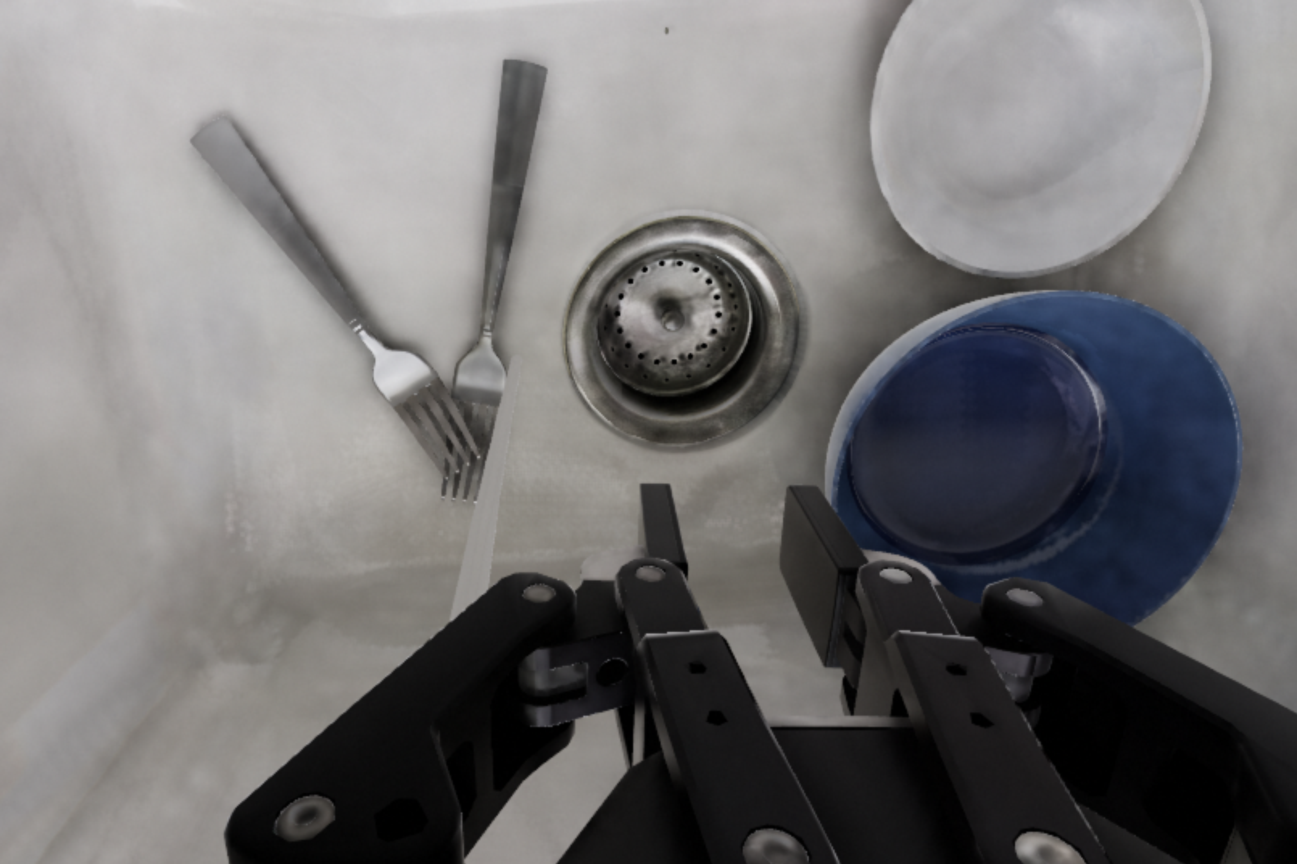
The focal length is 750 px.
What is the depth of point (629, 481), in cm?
38.5
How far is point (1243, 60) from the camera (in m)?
0.31
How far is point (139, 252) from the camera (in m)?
0.33
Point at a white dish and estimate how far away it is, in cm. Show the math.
Location: (1080, 74)
Endpoints: (897, 23), (1184, 167)
Span in the image = √((1184 - 897)² + (167 - 23)²) = 321 px
Real span ≈ 13.6 cm
Depth = focal length · real span / span in the image = 750 · 13.6 / 321 = 31.8 cm
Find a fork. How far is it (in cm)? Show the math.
Location: (405, 379)
Endpoints: (209, 122), (470, 464)
Span in the image = √((470 - 209)² + (464 - 122)²) = 430 px
Real span ≈ 18.8 cm
Depth = focal length · real span / span in the image = 750 · 18.8 / 430 = 32.8 cm
